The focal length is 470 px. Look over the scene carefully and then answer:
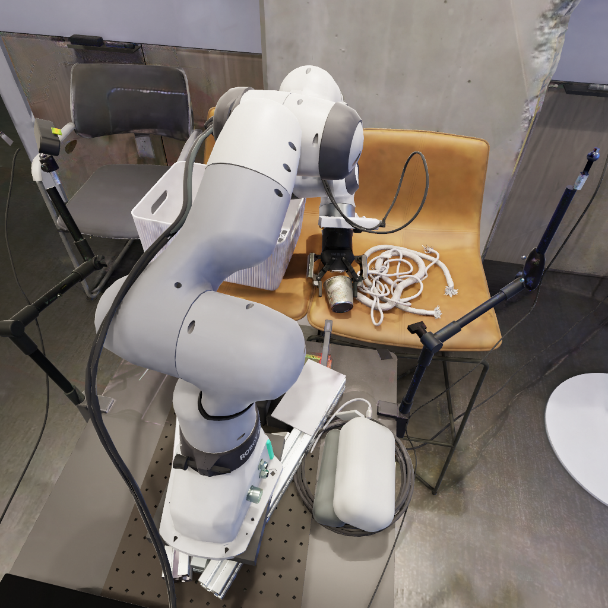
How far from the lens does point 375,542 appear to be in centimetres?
77.5

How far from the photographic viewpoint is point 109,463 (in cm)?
86.1

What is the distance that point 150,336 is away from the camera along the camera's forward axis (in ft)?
1.670

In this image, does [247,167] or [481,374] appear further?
[481,374]

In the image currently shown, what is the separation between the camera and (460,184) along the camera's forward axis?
1.271 metres

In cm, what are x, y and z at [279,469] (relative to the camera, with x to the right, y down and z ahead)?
(-4.1, 27.4, 77.7)

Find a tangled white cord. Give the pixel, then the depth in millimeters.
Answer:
[373, 295], 1163 millimeters

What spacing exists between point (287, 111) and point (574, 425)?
5.536ft

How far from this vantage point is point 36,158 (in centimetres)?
173.5

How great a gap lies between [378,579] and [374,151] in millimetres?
985

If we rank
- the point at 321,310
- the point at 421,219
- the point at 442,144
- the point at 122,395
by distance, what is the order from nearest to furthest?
the point at 122,395 → the point at 321,310 → the point at 442,144 → the point at 421,219

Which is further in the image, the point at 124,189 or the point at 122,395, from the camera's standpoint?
the point at 124,189

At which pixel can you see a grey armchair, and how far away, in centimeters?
[139, 95], 190.1 centimeters

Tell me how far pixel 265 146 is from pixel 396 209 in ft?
2.894

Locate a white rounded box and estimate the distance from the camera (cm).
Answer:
(367,465), 75.4 cm

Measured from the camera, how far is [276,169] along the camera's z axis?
0.543m

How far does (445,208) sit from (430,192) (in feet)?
0.214

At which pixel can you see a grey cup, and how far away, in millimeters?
(339, 292), 1104 millimeters

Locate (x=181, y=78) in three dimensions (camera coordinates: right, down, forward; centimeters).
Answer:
(-48.2, -89.0, 185.1)

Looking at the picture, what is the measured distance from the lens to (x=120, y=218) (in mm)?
1821

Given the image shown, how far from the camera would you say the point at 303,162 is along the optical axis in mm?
646
